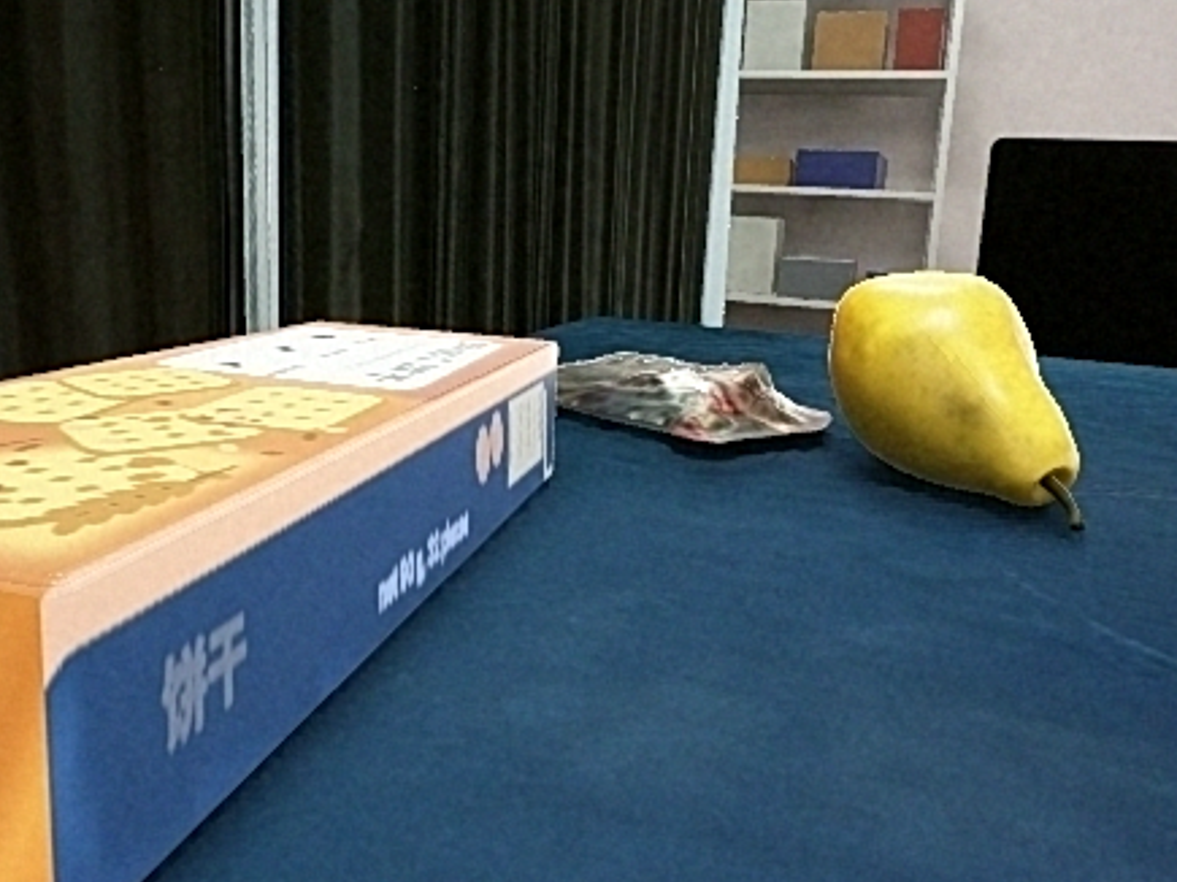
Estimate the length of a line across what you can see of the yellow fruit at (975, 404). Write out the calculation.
Physical span ≈ 6.2 cm
Edges: (868, 449), (1038, 378)
Span in the image = √((1038 − 868)² + (449 − 378)²) = 184 px
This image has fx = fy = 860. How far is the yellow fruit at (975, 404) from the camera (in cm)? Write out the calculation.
Distance = focal length × physical span / span in the image = 860 × 6.2 / 184 = 29.0 cm
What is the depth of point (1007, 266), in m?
1.591
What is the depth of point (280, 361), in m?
0.228
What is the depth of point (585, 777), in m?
0.140
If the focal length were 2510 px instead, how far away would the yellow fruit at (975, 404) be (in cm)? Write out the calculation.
Distance = focal length × physical span / span in the image = 2510 × 6.2 / 184 = 84.6 cm
